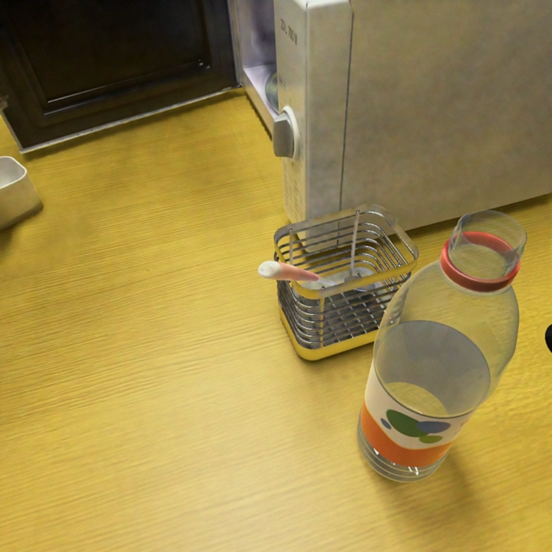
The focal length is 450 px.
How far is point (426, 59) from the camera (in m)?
0.348
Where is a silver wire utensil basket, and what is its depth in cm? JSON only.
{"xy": [305, 314], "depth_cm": 34.9}
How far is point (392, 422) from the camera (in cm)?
26.2
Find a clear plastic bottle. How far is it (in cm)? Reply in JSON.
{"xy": [445, 325], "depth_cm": 19.4}
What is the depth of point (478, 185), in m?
0.468
